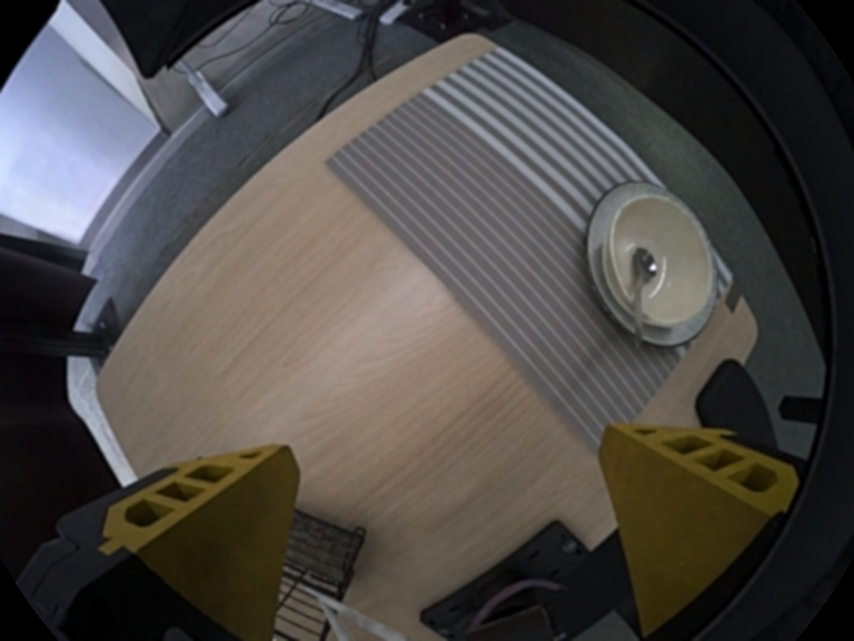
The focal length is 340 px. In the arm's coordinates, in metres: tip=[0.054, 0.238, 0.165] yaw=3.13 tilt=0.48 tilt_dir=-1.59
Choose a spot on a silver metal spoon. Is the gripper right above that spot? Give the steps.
Silver metal spoon: at (644, 256)
Going straight down, the gripper lands at: (443, 386)
Gap right in the picture ~ 0.217 m
Gap up in the picture ~ 0.114 m
Picture right, in the arm's axes = (cos(yaw), sin(yaw)) = (cos(3.13), sin(3.13)) = (-1.000, 0.012)
Picture up, in the arm's axes = (-sin(yaw), cos(yaw)) = (-0.012, -1.000)
Move = gap right * picture right + gap up * picture up = 0.217 * (-1.000, 0.012) + 0.114 * (-0.012, -1.000) = (-0.218, -0.111) m
Target = tip + move = (0.054, 0.238) + (-0.218, -0.111) = (-0.164, 0.127) m
Length of the move = sqrt((-0.218)**2 + (-0.111)**2) = 0.245 m
Lined up (within 0.02 m)? 0.245 >= 0.02, so no
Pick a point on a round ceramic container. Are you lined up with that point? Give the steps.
Round ceramic container: at (692, 288)
Going straight down, the gripper lands at: (443, 386)
Gap right in the picture ~ 0.252 m
Gap up in the picture ~ 0.073 m
Picture right, in the arm's axes = (cos(yaw), sin(yaw)) = (cos(3.13), sin(3.13)) = (-1.000, 0.012)
Picture up, in the arm's axes = (-sin(yaw), cos(yaw)) = (-0.012, -1.000)
Move = gap right * picture right + gap up * picture up = 0.252 * (-1.000, 0.012) + 0.073 * (-0.012, -1.000) = (-0.253, -0.070) m
Target = tip + move = (0.054, 0.238) + (-0.253, -0.070) = (-0.199, 0.168) m
Length of the move = sqrt((-0.253)**2 + (-0.070)**2) = 0.263 m
Lined up (within 0.02 m)? 0.263 >= 0.02, so no
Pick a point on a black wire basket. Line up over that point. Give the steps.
Black wire basket: at (286, 574)
Going straight down, the gripper lands at: (443, 386)
Gap right in the picture ~ -0.120 m
Gap up in the picture ~ -0.127 m
Picture right, in the arm's axes = (cos(yaw), sin(yaw)) = (cos(3.13), sin(3.13)) = (-1.000, 0.012)
Picture up, in the arm's axes = (-sin(yaw), cos(yaw)) = (-0.012, -1.000)
Move = gap right * picture right + gap up * picture up = -0.120 * (-1.000, 0.012) + (-0.127) * (-0.012, -1.000) = (0.122, 0.126) m
Target = tip + move = (0.054, 0.238) + (0.122, 0.126) = (0.176, 0.364) m
Length of the move = sqrt(0.122**2 + 0.126**2) = 0.175 m
Lined up to begin with (within 0.02 m)? 0.175 >= 0.02, so no
